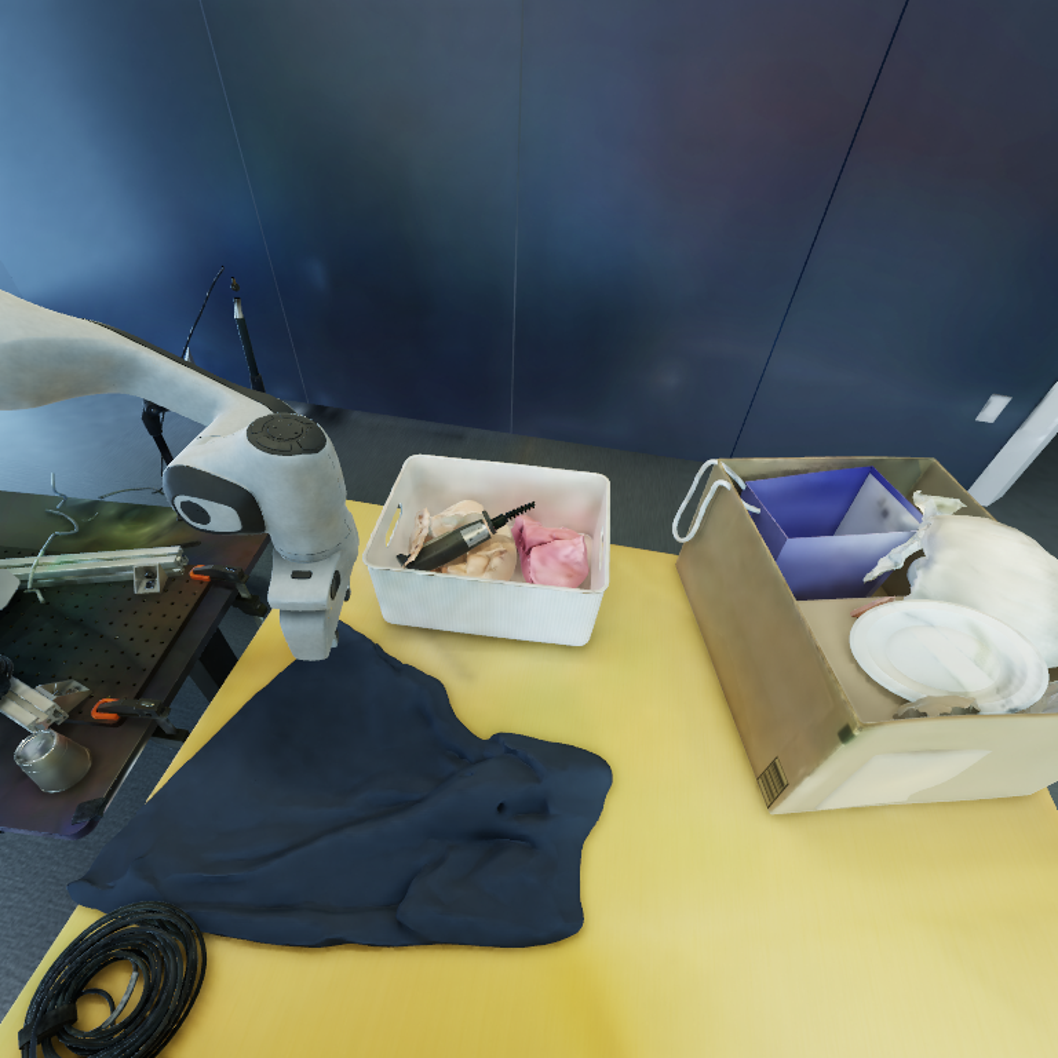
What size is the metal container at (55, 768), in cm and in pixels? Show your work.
Real size: about 8.8 cm
Opposite edges: (30, 735), (77, 782)
Size in the image = sqrt((77 - 30)^2 + (782 - 735)^2) = 66 px
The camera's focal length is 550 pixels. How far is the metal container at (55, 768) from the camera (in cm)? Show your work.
Depth = focal length * real size / size in the image = 550 * 8.8 / 66 = 73.3 cm
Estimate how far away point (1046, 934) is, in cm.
67.8
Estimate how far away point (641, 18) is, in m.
1.62
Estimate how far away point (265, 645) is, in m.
0.92
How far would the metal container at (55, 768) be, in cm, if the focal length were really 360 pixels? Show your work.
Depth = focal length * real size / size in the image = 360 * 8.8 / 66 = 48.0 cm
